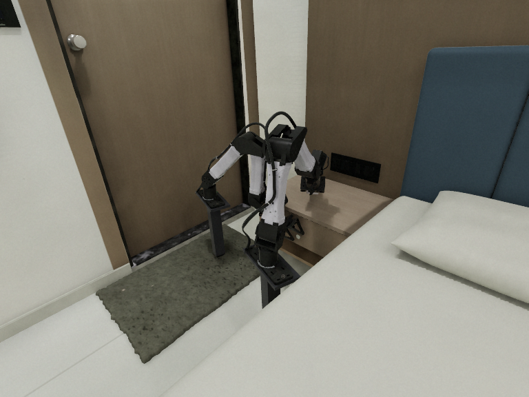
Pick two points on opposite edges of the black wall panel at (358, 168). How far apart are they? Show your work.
Actual size ~ 25.5 cm
Edge pixels: (330, 161), (379, 173)
Apparent size = sqrt((379 - 330)**2 + (173 - 161)**2) = 50 px
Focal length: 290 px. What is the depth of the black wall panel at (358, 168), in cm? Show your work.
Distance = focal length * actual size / apparent size = 290 * 25.5 / 50 = 147.9 cm
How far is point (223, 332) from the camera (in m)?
1.151
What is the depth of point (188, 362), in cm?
104.7
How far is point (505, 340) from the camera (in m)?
0.605
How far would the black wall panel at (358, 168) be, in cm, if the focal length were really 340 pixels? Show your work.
Distance = focal length * actual size / apparent size = 340 * 25.5 / 50 = 173.4 cm
